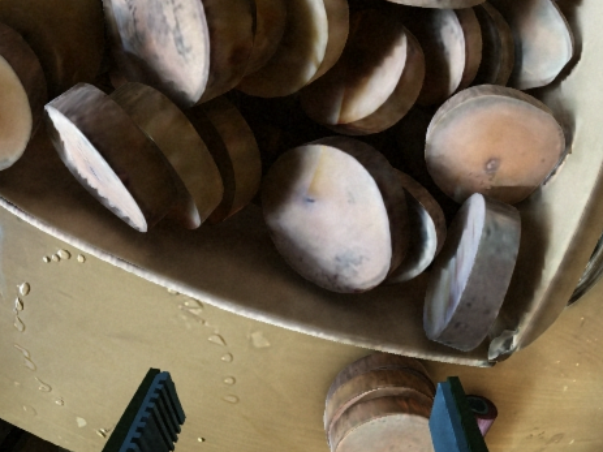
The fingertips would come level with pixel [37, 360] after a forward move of 80 millimetres.
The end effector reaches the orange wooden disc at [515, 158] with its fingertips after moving 96 millimetres to the right, 61 millimetres up and 84 millimetres forward.
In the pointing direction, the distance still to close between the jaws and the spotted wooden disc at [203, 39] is 40 millimetres.
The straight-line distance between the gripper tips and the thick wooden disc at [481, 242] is 93 millimetres.
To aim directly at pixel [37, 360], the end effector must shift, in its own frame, down.
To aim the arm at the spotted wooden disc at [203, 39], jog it 31 millimetres to the left and 111 millimetres up.
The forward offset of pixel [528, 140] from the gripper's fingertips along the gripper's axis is 80 millimetres.
